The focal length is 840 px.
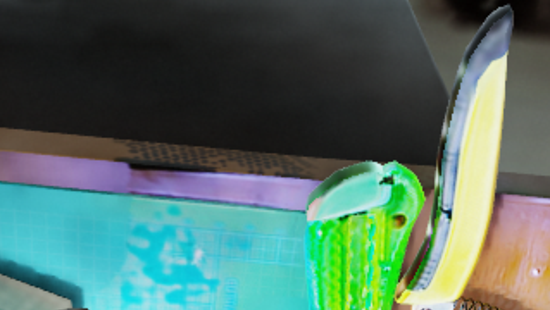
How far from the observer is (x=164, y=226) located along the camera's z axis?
267 millimetres

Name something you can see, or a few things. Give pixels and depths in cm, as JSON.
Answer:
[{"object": "large green utility knife", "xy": [362, 269], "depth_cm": 26.9}, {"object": "yellow-handled wire stripper", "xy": [469, 99], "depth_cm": 23.5}]

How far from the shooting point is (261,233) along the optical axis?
26.8 cm

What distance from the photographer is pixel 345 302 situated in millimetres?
271

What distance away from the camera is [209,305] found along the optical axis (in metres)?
0.28

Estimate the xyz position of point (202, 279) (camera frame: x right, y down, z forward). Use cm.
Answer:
(-2.4, 4.2, 27.7)

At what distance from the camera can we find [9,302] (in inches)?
10.77

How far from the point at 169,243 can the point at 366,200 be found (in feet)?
0.22

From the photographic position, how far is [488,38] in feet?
0.75

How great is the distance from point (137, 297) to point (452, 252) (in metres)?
0.11

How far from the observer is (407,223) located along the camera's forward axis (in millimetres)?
258

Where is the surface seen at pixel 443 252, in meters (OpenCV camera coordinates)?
(0.053, 0.031, 0.260)

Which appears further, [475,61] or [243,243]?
[243,243]

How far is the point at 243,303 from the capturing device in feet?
0.92

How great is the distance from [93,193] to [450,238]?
4.41 inches

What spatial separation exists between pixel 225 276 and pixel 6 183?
2.97 inches

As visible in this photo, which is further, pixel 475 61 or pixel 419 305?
pixel 419 305
